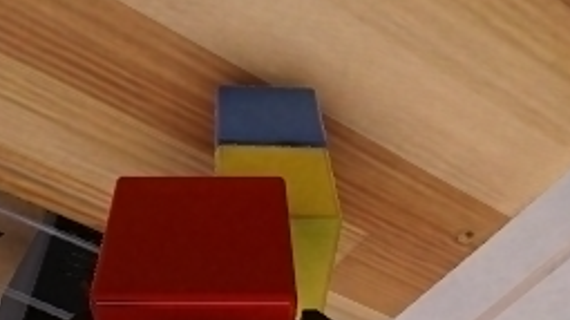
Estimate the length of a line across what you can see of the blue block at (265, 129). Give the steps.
Physical span: about 2.8 cm
Endpoints: (215, 129), (323, 129)
Span in the image = 323 - 215 = 108 px
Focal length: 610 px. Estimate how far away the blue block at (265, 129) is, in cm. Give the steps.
Distance from the camera = focal length * physical span / span in the image = 610 * 2.8 / 108 = 15.8 cm
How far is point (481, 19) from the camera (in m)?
0.164
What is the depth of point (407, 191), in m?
0.201
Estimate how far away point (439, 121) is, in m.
0.185
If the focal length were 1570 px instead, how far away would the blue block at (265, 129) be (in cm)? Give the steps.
Distance from the camera = focal length * physical span / span in the image = 1570 * 2.8 / 108 = 40.7 cm
